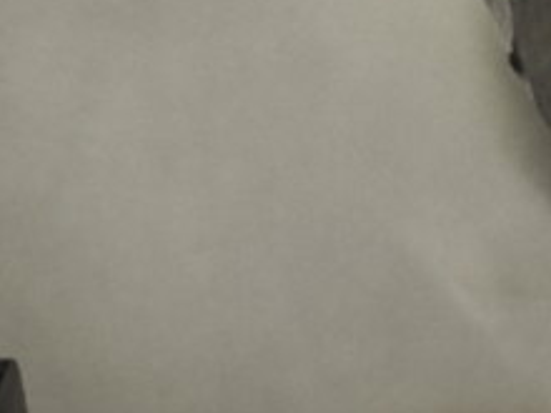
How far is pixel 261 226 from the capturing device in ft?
1.141

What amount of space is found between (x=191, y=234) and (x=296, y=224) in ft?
0.110

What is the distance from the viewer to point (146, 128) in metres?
0.343

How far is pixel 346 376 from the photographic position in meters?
0.359

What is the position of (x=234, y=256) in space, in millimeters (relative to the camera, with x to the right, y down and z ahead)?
(-13, 16, 351)

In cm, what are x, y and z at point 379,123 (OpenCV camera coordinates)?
(3.2, -2.5, 33.5)

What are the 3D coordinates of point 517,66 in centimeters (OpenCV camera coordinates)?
(5.8, -3.4, 26.1)

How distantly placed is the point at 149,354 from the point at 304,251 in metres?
0.063

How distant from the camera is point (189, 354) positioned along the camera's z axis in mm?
363

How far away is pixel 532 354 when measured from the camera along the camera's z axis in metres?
0.350

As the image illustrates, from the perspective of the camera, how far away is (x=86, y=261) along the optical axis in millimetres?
357

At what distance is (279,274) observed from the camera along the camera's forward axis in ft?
1.153

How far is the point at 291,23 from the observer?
1.080 ft

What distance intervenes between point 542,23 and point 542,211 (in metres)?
0.099

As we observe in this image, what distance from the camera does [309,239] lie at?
0.347 meters
